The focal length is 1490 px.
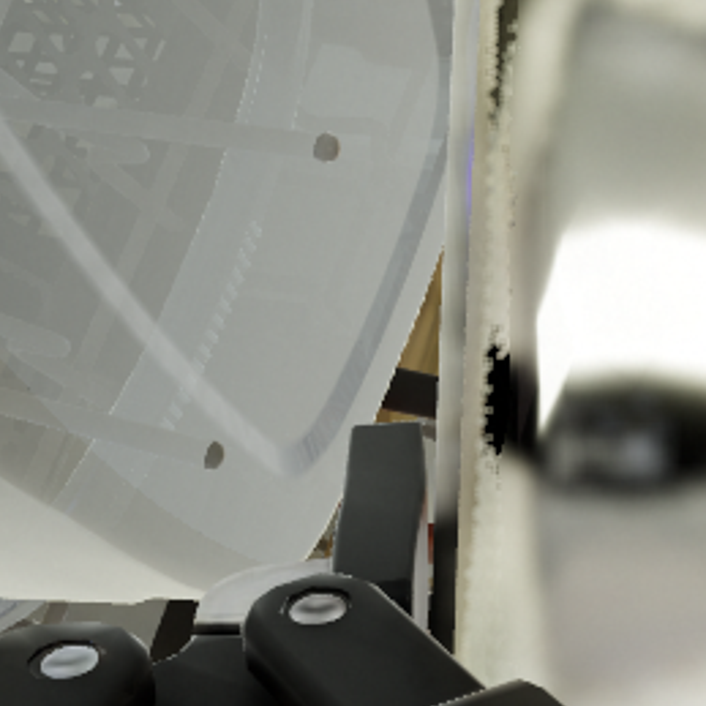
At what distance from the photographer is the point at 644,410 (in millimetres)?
149

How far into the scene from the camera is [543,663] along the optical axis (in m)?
0.156

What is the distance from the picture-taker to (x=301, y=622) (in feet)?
0.380

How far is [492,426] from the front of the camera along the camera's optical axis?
14.4cm

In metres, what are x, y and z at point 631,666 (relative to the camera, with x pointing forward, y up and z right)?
(0.158, -0.034, 0.030)

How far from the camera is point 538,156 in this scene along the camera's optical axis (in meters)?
0.144

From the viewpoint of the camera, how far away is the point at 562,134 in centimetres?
14.4

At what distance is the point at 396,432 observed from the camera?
0.513 ft

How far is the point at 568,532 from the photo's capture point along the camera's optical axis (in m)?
0.151

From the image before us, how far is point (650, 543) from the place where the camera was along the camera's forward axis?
0.502 ft

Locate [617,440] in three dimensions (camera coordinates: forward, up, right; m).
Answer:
(0.149, -0.009, 0.027)

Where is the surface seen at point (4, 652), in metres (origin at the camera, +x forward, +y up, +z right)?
(0.115, -0.023, -0.026)
